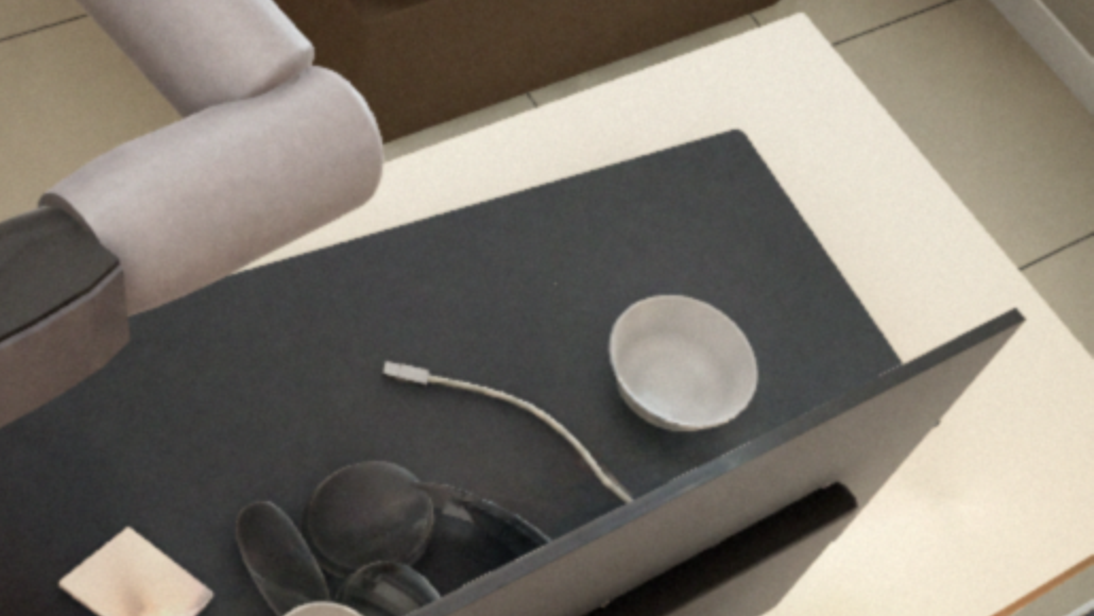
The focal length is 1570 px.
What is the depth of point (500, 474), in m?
1.240
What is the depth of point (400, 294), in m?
1.302
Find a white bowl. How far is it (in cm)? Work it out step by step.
Position in the image: (712, 368)
Endpoints: (609, 363), (756, 363)
Span in pixels = 756 - 609 = 147 px
True span ≈ 12.4 cm
Depth = focal length * true span / span in pixels = 1570 * 12.4 / 147 = 132.4 cm
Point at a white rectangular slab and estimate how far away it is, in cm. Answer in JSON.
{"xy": [145, 578], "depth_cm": 113.4}
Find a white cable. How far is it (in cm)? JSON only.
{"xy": [396, 368], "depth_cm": 126.0}
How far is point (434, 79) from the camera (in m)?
2.275
